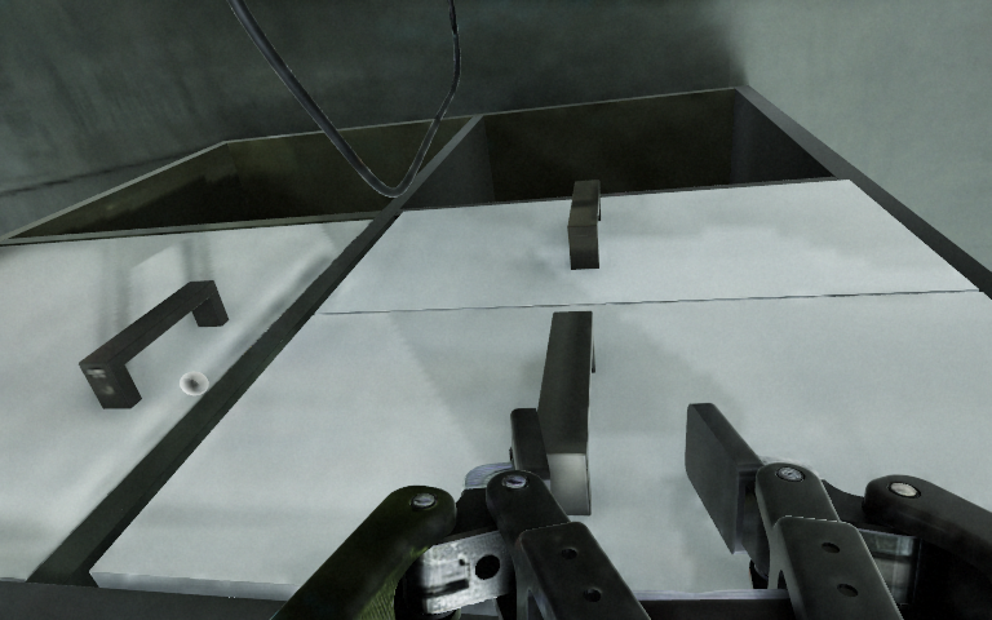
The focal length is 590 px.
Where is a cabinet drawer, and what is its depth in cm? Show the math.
Position in the image: (583, 235)
Endpoints: (369, 250), (910, 231)
Apparent span = √((910 − 369)² + (250 − 231)²) = 541 px
Physical span ≈ 31.9 cm
Distance from the camera = focal length × physical span / apparent span = 590 × 31.9 / 541 = 34.8 cm
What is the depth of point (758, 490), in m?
0.117
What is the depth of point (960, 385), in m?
0.208
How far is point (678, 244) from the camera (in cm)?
34.3
